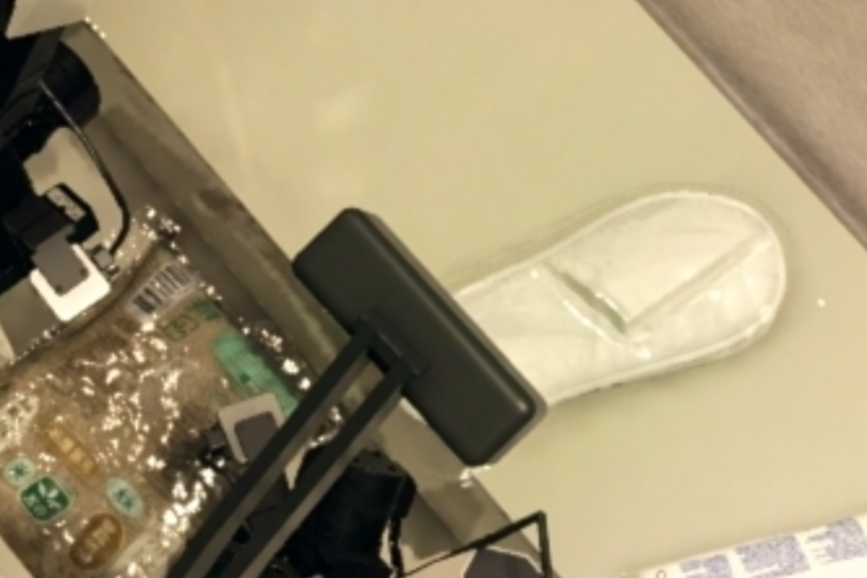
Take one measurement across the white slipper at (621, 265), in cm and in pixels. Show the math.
Physical span ≈ 12.6 cm
Edge pixels: (598, 203), (665, 379)
Apparent span = √((665 - 598)² + (379 - 203)²) = 188 px
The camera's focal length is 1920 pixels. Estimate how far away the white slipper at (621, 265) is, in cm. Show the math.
Distance from the camera = focal length × physical span / apparent span = 1920 × 12.6 / 188 = 128.7 cm
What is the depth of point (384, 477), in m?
1.21
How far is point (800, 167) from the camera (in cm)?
137.0
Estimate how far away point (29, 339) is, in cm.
143.3
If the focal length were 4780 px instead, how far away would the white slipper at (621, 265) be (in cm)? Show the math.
Distance from the camera = focal length × physical span / apparent span = 4780 × 12.6 / 188 = 320.4 cm
